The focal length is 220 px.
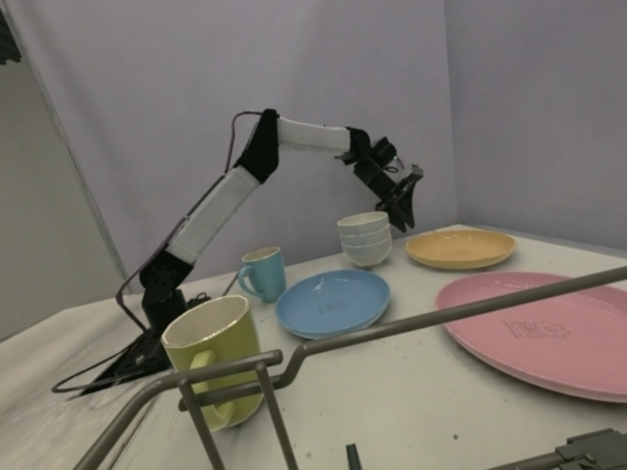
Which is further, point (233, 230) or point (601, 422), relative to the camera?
point (233, 230)

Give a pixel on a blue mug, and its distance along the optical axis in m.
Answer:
(267, 279), 0.429 m

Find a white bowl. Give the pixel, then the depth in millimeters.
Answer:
[351,228], 470 millimeters

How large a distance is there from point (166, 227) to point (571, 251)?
3.057 feet

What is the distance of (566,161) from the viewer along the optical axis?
0.42m

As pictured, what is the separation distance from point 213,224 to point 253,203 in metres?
0.27

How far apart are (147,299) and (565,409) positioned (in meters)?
0.50

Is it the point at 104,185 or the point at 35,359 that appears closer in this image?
the point at 35,359

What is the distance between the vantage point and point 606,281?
7.4 centimetres

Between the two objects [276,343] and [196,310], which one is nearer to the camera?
[196,310]

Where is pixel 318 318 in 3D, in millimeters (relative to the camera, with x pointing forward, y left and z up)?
(358, -9, -138)

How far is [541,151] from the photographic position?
0.45 metres

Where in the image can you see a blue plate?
[339,311]

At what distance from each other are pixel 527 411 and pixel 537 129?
0.54 meters

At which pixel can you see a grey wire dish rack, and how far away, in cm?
[120,423], 5.9 cm

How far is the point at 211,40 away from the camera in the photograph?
0.56 metres

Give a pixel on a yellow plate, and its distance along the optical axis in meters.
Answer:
[452, 247], 0.510 meters

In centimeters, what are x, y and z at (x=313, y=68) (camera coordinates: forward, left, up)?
(59.9, 0.1, 45.9)

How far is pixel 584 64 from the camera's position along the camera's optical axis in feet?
1.20

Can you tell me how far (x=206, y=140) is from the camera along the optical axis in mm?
608

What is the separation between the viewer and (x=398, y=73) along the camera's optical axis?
0.62 meters

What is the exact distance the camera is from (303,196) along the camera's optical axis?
26.23 inches
